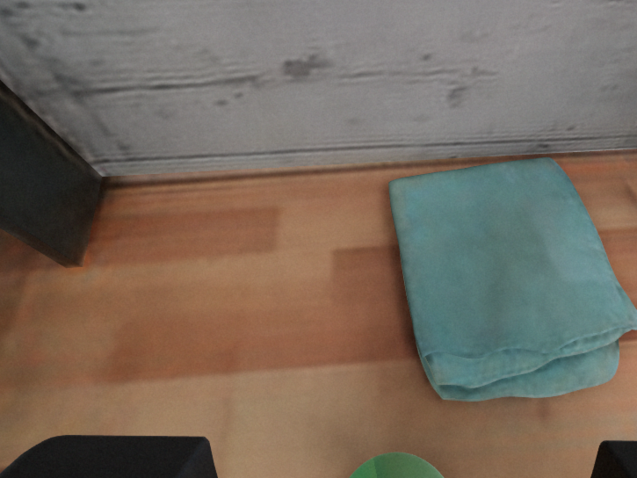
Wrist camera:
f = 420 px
Relative to the camera, the turquoise folded cloth at <519, 249> sits at a depth of 19.9 centimeters.
Relative to the camera, the point at <387, 349> sits at a depth of 20.0 centimeters.
Relative to the camera, the point at <351, 10> sits at a depth of 15.9 centimeters.
Relative to the camera, the point at <510, 407> sits at a depth of 17.8 centimeters.
Relative to the camera, the point at <271, 259> sits at a depth of 23.1 centimeters.
